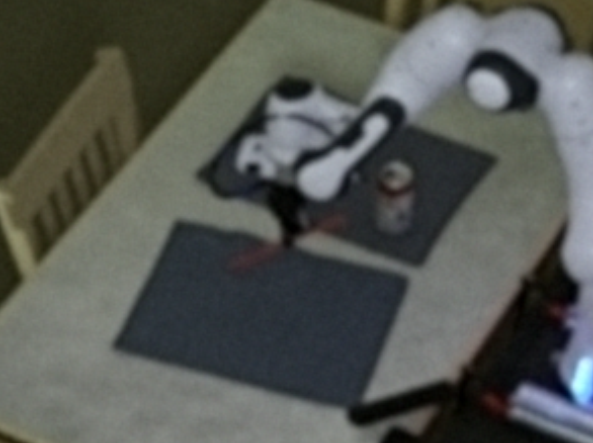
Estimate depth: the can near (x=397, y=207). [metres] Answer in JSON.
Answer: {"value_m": 4.86}
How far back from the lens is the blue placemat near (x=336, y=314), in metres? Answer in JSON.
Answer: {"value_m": 4.78}
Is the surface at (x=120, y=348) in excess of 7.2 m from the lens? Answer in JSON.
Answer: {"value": false}
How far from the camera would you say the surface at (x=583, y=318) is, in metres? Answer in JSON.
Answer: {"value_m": 4.54}
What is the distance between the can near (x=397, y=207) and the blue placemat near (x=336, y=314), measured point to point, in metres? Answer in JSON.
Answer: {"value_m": 0.23}
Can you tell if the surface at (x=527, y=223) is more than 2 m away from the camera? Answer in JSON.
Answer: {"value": true}
